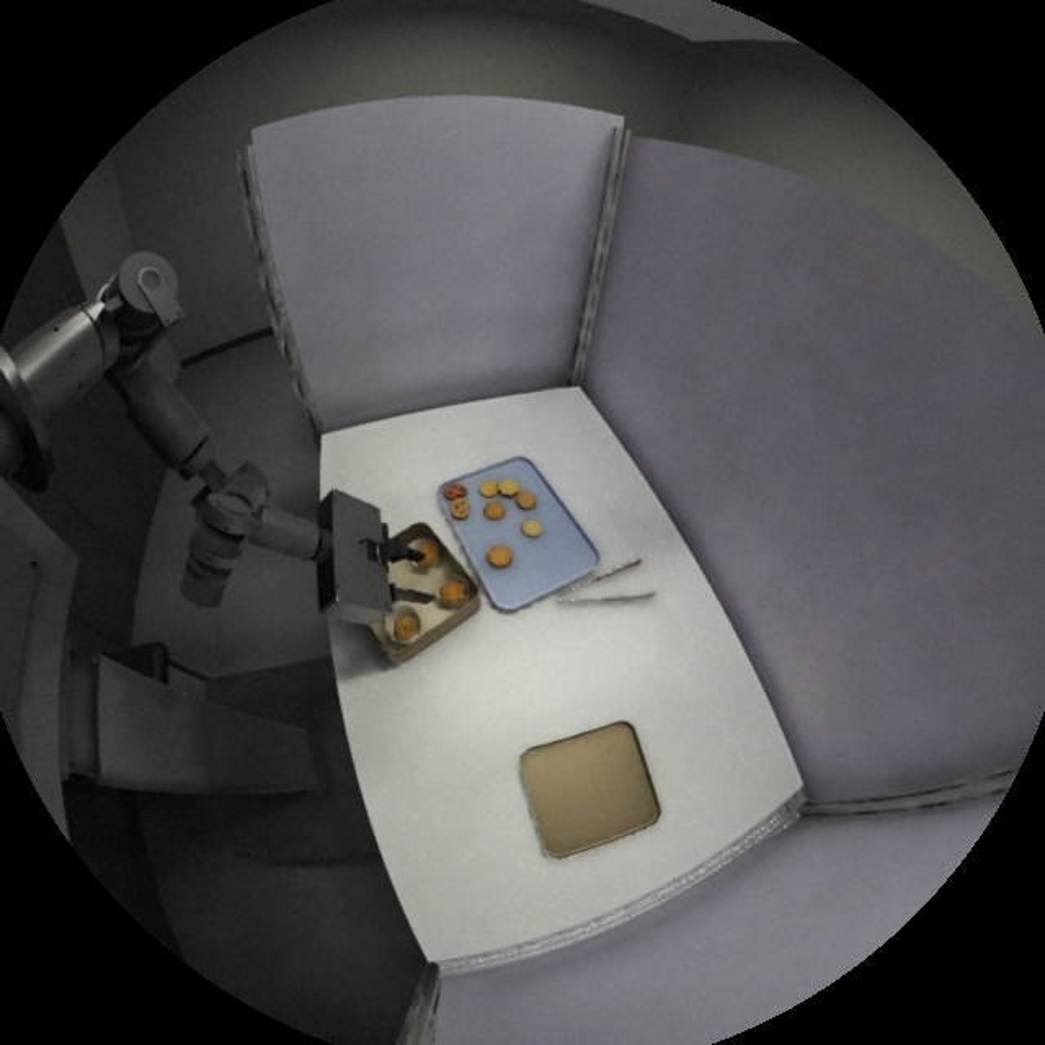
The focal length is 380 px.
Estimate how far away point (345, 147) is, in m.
0.39
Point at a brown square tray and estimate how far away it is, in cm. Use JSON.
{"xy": [585, 778], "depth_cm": 48.3}
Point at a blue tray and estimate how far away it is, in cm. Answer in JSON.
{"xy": [536, 562], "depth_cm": 68.8}
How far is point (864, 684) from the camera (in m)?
0.36
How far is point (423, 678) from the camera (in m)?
0.56
